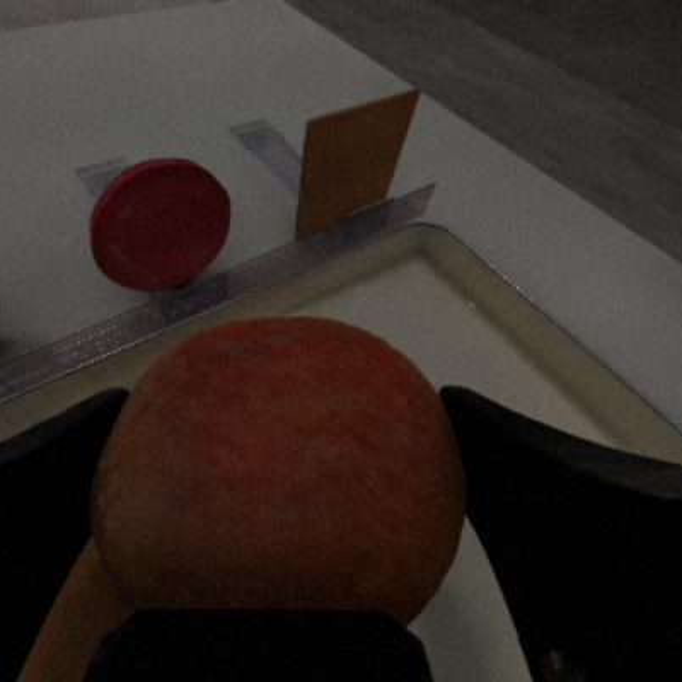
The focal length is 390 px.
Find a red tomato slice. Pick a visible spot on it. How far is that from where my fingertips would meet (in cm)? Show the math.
Where the fingertips would meet: at (286, 419), depth ≈ 11.7 cm
Red tomato slice: at (149, 205), depth ≈ 19.1 cm
Ahead = object depth - fingertip depth = 19.1 - 11.7 = 7.4 cm
Right of the fingertips ≈ -7.0 cm
Down from the fingertips ≈ -9.0 cm
Distance = sqrt(ahead^2 + right^2 + down^2) = sqrt(7.4^2 + (-7.0)^2 + (-9.0)^2) = 13.6 cm
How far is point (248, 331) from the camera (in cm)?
10.6
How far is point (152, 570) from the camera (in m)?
0.073
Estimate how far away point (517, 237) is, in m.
0.315
